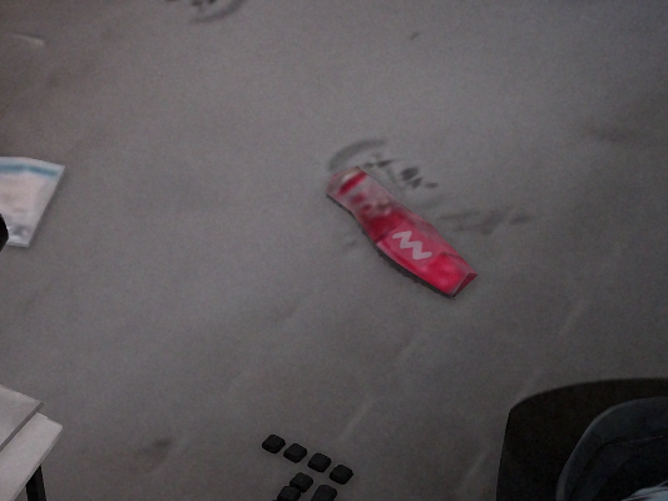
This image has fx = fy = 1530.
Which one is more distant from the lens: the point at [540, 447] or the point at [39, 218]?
The point at [39, 218].

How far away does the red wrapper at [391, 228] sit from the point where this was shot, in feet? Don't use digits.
Six feet.

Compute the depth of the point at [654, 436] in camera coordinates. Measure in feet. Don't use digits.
Four feet.

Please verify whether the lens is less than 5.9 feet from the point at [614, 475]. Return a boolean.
True

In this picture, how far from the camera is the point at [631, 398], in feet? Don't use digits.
Five feet.

